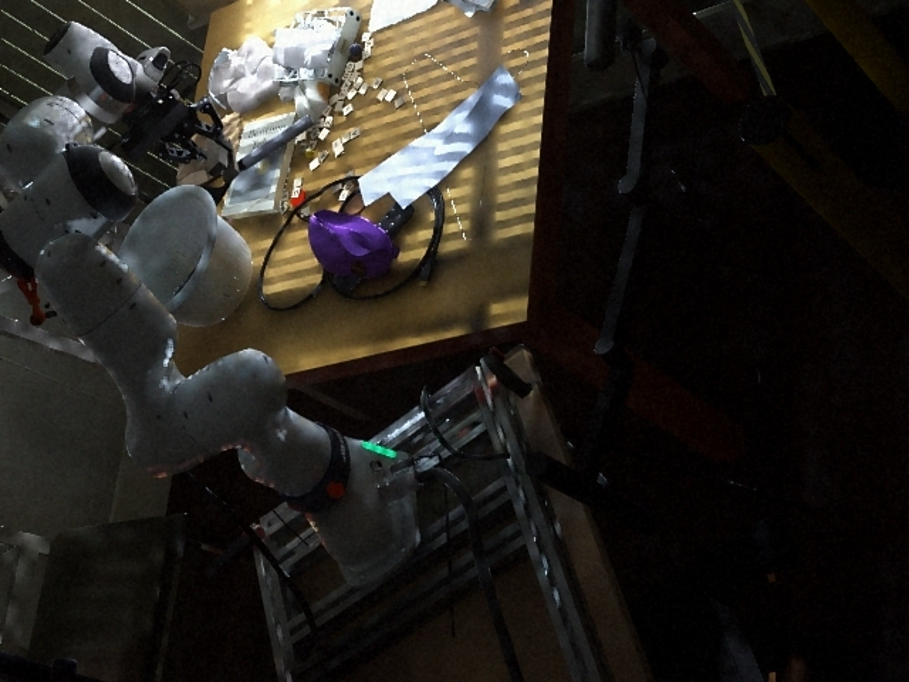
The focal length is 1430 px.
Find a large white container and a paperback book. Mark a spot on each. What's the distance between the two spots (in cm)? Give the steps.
Large white container: pixel (158, 218), depth ≈ 263.2 cm
Paperback book: pixel (249, 196), depth ≈ 268.4 cm
Offset across the image ≈ 16.6 cm
Depth offset = 268.4 - 263.2 = 5.2 cm
Total distance = sqrt(offset across the image^2 + depth offset^2) = sqrt(16.6^2 + 5.2^2) = 17.4 cm
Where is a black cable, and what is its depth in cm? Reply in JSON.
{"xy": [438, 233], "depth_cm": 234.4}
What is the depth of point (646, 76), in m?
1.888
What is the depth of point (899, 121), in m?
2.702
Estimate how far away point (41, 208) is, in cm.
185.9
